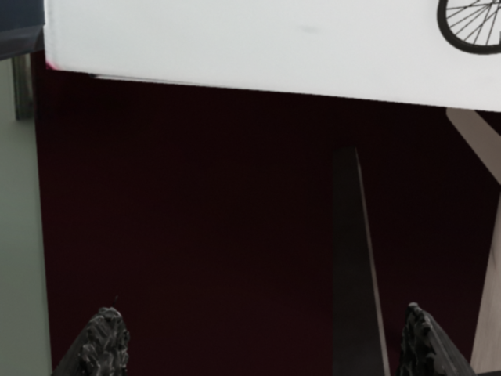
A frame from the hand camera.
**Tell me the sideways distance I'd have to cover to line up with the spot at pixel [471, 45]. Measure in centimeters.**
right: 11.0 cm

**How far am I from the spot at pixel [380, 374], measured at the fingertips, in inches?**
about 14.7 in

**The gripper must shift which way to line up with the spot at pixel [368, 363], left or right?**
right

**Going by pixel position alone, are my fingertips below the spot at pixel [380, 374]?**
no

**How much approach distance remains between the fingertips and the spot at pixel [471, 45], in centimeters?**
about 19.4 cm

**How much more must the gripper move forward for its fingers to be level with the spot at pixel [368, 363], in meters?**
about 0.173 m

